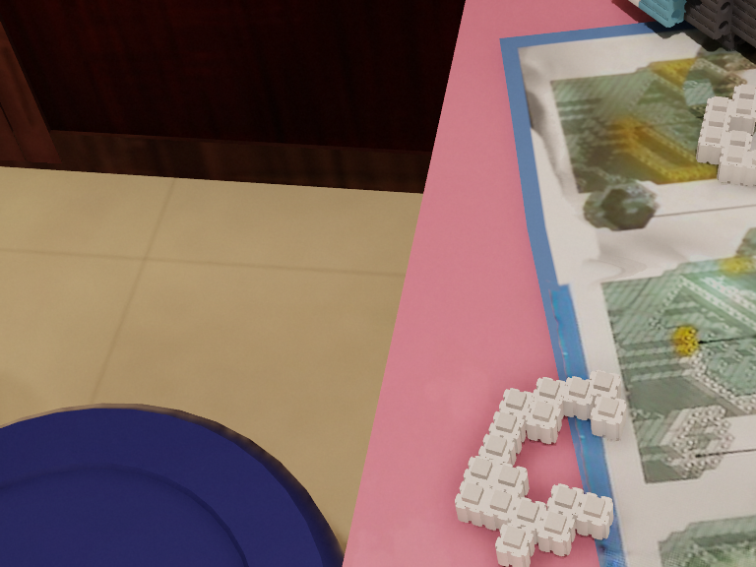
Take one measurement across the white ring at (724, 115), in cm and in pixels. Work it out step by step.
True size ~ 1.2 cm
Opposite edges: (700, 134), (753, 134)
Size in pixels = 753 - 700 = 53 px
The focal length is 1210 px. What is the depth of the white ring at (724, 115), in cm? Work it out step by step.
Depth = focal length * true size / size in pixels = 1210 * 1.2 / 53 = 27.4 cm
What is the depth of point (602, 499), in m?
0.226
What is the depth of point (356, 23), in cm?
96.4
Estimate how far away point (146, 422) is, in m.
0.630
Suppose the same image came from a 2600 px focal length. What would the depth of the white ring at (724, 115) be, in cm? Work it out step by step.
Depth = focal length * true size / size in pixels = 2600 * 1.2 / 53 = 58.9 cm
